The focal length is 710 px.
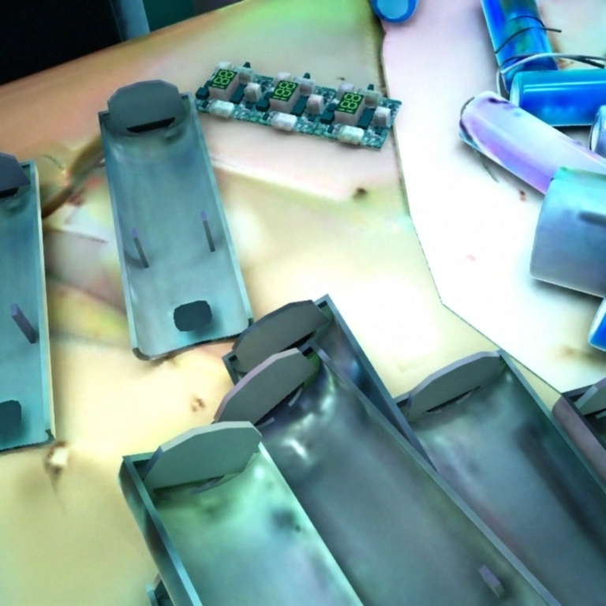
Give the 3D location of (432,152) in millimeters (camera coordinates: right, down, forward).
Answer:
(44, -51, 243)

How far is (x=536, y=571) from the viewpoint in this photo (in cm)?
16.0

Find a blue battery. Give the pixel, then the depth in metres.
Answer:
(528,87), 0.232 metres

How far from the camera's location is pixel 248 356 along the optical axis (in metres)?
0.19

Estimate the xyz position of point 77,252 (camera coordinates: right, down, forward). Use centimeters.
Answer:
(-7.2, -1.6, 23.0)

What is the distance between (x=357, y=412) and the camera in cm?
16.3

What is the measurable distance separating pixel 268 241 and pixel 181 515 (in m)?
0.10

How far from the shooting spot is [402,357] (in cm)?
19.8

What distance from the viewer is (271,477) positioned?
149mm

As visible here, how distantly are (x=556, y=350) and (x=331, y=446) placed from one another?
0.237 feet

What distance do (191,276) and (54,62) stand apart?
438 mm

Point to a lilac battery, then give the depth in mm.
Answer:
(499,124), 224 mm

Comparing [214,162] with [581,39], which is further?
[581,39]

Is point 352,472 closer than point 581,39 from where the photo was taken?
Yes

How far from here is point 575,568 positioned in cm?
16.0

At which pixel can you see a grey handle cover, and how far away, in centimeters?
[166,254], 22.3 centimeters

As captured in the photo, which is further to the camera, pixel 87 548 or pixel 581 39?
pixel 581 39

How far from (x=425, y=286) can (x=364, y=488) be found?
7.5 centimetres

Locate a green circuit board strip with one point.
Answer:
(294, 111)

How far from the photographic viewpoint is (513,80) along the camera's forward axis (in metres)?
0.24

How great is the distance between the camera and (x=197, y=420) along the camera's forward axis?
0.628 ft
